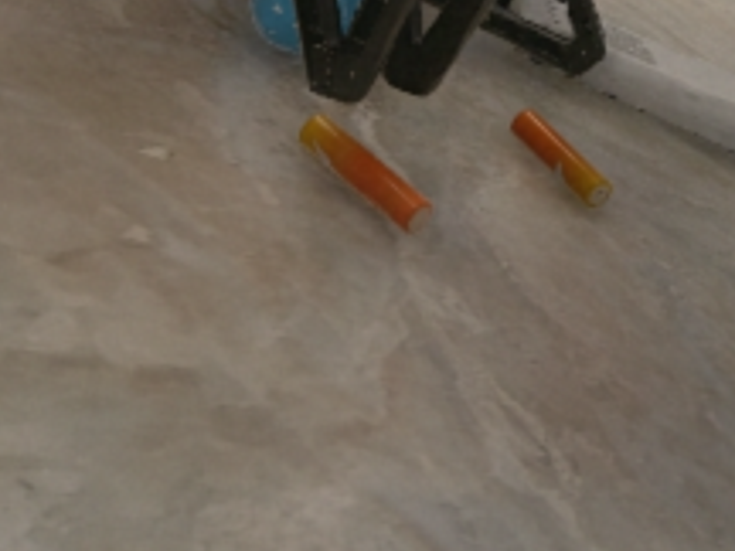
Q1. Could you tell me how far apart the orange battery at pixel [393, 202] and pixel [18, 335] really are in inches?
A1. I get 5.3 inches.

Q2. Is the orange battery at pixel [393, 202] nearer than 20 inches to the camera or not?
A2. yes

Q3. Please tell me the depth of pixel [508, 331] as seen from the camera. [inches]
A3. Approximately 13.9 inches.

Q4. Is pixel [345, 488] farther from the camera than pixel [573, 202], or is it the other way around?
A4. Pixel [573, 202] is more distant.

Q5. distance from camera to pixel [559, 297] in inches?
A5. Approximately 15.1 inches.

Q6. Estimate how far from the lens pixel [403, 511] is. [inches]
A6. I'd estimate 10.6 inches.

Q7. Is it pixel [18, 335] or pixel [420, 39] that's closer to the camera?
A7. Pixel [18, 335].

